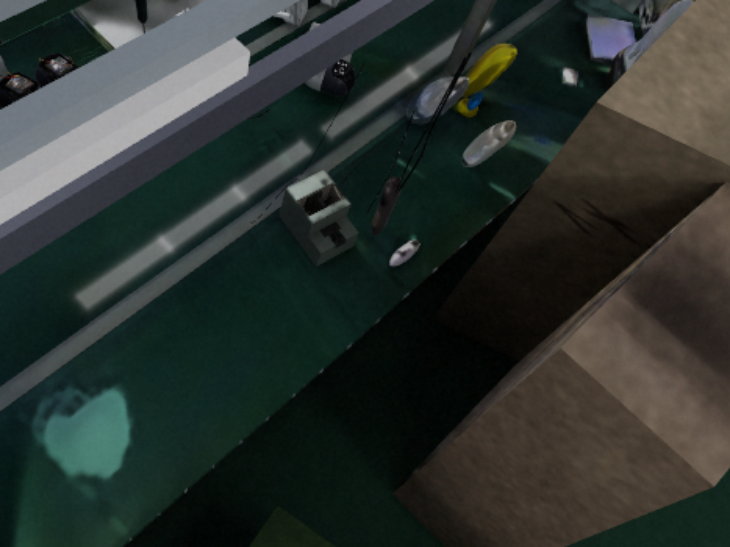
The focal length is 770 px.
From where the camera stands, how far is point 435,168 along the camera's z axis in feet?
7.65

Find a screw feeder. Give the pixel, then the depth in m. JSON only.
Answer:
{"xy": [313, 222], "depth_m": 1.972}

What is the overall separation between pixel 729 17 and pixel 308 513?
1.90 m

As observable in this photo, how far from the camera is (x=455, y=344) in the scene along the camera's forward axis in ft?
9.60

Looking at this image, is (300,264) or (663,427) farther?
(300,264)

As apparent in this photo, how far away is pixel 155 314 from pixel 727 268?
135.5cm

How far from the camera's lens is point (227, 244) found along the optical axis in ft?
6.74

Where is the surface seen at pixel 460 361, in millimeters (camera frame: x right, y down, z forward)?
(358, 333, 2896)

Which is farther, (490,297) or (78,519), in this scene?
(490,297)

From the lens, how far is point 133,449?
1.76m

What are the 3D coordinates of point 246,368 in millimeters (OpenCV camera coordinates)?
(-297, 237, 1910)

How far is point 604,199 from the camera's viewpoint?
203.8 cm

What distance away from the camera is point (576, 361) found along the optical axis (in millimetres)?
1596

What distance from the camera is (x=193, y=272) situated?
1998 millimetres

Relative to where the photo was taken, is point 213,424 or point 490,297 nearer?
point 213,424

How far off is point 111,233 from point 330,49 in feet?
2.54

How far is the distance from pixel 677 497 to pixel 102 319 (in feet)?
4.53

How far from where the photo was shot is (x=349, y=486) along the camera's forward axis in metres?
2.59
